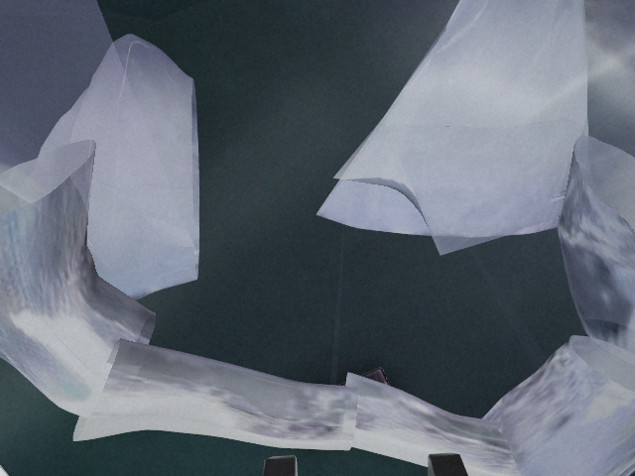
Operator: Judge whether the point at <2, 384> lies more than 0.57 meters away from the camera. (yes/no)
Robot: No.
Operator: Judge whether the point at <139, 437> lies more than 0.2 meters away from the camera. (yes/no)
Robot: Yes.
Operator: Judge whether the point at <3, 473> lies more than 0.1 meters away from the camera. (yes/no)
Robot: Yes.
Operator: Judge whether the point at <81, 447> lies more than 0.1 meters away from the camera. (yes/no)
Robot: Yes.
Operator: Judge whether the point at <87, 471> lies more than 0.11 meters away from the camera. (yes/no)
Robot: Yes.
